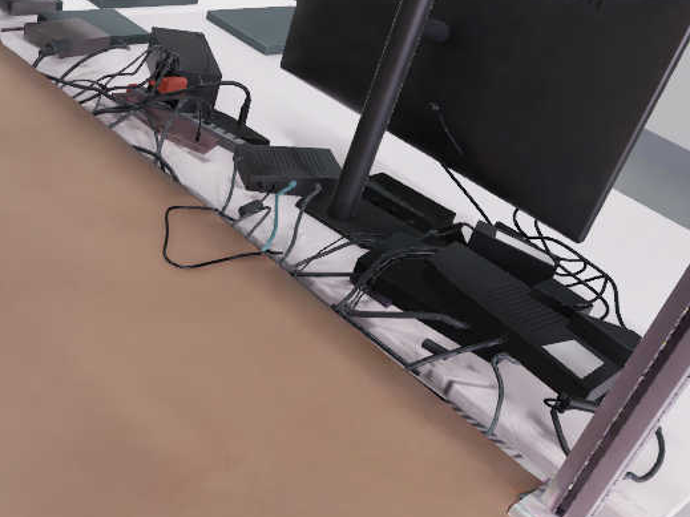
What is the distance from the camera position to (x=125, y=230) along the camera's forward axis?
1.02m

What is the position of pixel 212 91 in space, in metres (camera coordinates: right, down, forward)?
(-0.205, -0.258, 1.379)

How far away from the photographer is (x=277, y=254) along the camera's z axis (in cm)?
107.1

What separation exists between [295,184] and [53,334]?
1.565 feet

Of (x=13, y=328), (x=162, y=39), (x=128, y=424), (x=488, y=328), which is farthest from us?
(x=162, y=39)

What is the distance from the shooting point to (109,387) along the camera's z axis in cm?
79.6

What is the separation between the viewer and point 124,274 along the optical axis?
950 mm

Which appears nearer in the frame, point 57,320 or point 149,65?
point 57,320

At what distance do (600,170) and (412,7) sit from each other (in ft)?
0.93

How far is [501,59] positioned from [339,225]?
283 millimetres

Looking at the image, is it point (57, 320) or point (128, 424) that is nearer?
point (128, 424)

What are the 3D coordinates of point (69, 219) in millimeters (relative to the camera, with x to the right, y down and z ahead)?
(-316, -45, 1007)

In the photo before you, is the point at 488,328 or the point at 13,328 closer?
the point at 13,328

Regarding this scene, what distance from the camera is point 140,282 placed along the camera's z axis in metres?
0.95

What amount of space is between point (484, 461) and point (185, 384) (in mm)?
291

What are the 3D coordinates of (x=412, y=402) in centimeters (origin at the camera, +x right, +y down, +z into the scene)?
(6.6, 14.4, 91.2)

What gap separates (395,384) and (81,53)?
0.84 meters

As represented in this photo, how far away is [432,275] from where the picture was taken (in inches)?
42.10

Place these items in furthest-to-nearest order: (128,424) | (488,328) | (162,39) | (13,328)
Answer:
1. (162,39)
2. (488,328)
3. (13,328)
4. (128,424)

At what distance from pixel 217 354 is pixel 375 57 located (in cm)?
51.0

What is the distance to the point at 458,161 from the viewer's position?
1165mm

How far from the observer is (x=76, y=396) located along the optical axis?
2.537 feet

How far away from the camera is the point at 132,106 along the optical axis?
4.138 ft
